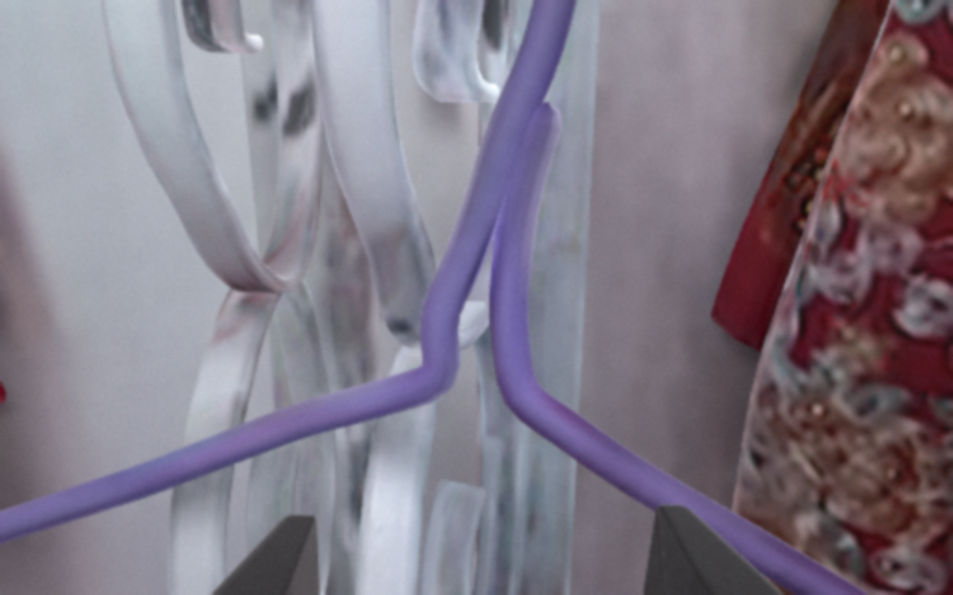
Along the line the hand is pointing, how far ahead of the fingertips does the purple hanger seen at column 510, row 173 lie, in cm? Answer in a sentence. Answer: To be level with the purple hanger seen at column 510, row 173, the gripper must still advance 4.5 cm.
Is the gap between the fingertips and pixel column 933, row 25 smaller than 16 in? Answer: Yes
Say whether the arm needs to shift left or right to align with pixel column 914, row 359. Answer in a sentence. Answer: To center on pixel column 914, row 359, the arm must translate right.
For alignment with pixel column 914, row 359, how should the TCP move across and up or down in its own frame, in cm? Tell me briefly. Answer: You'd move 13.8 cm right and 10.8 cm down.
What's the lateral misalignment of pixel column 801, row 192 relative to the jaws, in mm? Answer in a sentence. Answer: To line the gripper up with pixel column 801, row 192, it needs to move 124 mm right.
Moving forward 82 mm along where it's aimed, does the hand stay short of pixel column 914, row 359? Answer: Yes
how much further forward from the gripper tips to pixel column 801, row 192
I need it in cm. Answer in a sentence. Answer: Moving straight along its axis, the tool tip reaches the level of pixel column 801, row 192 after 29.4 cm.
